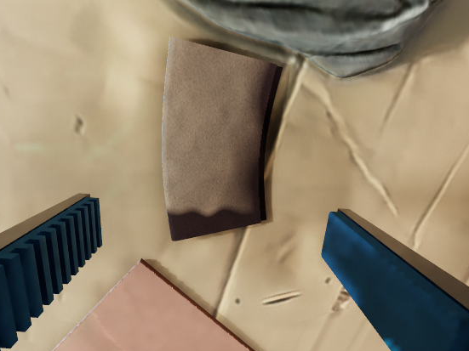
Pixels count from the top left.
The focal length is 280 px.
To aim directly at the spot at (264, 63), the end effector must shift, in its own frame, up.
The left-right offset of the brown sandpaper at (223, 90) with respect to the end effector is 4 millimeters to the right.
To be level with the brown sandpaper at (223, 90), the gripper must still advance 42 millimeters.
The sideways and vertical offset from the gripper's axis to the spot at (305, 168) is 43 millimeters to the right and 10 millimeters up.
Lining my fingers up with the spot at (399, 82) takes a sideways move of 78 millimeters to the right.
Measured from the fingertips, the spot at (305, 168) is 65 millimeters away.
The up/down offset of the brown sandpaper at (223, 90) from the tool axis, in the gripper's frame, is 44 millimeters up.
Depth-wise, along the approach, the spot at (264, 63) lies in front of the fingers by 44 millimeters.
